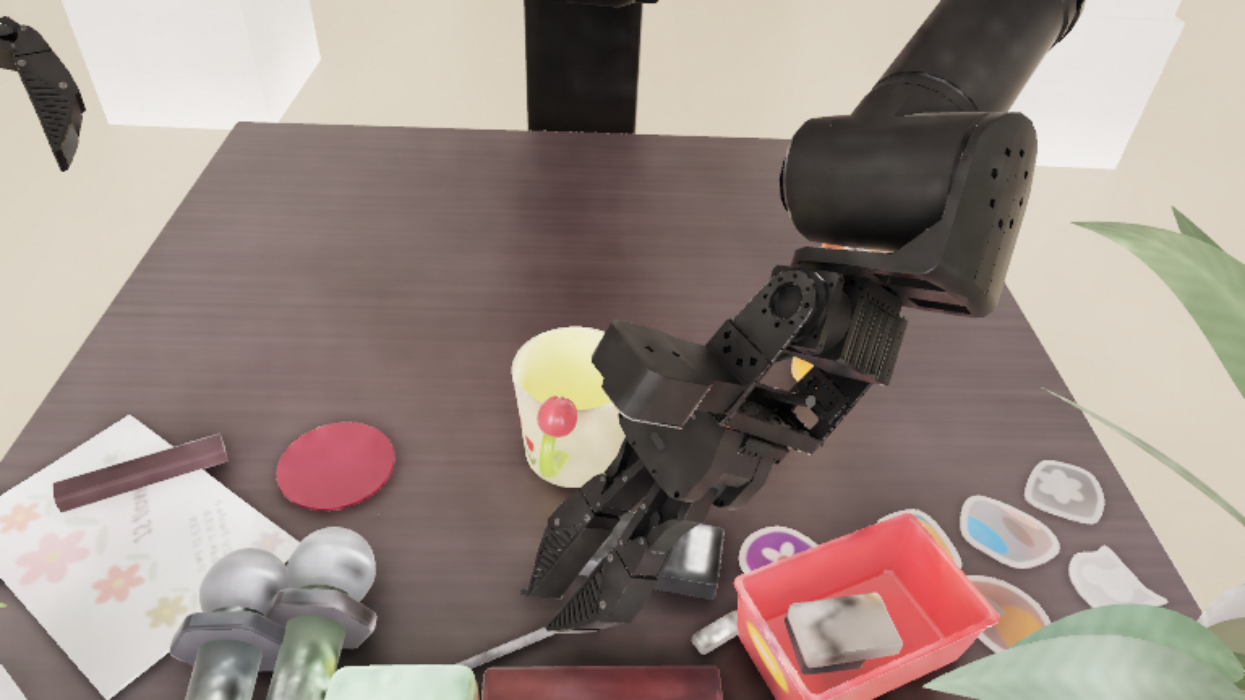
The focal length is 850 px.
Which has the lower depth value, the long thin gray strip or the red round coaster? Answer: the long thin gray strip
Is the red round coaster small enough across to fit a 18 cm opening? Answer yes or no. Answer: yes
i need the depth for the gray ball-ended cylinder at (315,632) Answer: 51.9 cm
